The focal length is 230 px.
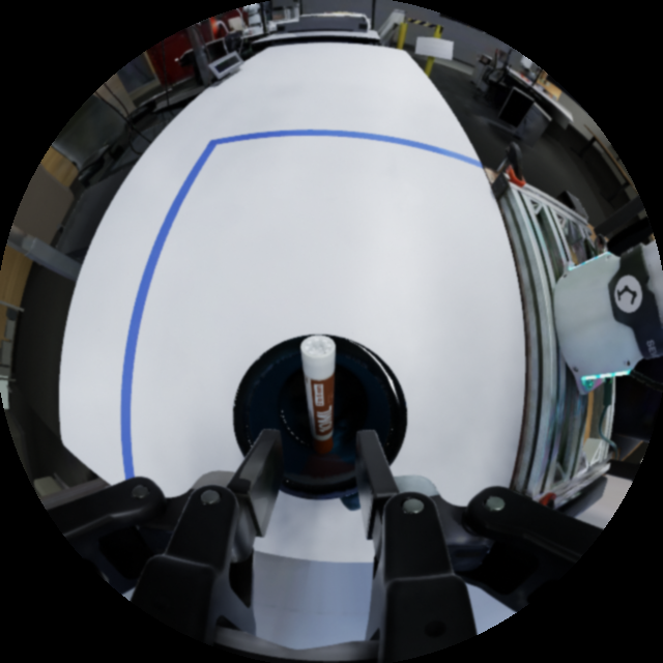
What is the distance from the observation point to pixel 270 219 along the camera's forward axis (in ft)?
0.839

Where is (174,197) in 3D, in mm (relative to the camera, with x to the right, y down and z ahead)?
(-255, -218, 272)

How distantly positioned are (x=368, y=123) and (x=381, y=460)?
48.9 cm

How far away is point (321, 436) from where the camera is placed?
0.162 m

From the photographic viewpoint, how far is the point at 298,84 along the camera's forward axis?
0.355 m

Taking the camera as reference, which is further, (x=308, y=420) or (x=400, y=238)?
(x=400, y=238)

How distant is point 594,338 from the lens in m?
0.134

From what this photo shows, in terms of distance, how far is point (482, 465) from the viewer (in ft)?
0.650

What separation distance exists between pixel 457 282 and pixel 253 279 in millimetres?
233

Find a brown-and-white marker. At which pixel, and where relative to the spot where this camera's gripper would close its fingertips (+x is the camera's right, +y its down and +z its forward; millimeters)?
(320, 347), offset (-1, -39, 45)

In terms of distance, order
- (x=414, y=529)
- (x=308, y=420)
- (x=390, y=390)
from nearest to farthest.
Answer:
(x=414, y=529), (x=390, y=390), (x=308, y=420)

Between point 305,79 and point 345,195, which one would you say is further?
point 305,79

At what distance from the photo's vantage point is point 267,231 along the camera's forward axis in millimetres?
252

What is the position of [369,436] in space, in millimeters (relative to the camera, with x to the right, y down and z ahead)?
(13, 37, 76)

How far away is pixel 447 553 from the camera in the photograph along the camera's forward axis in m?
0.023

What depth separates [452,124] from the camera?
0.317 m

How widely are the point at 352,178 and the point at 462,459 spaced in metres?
0.376

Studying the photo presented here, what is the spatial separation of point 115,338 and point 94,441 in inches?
7.05
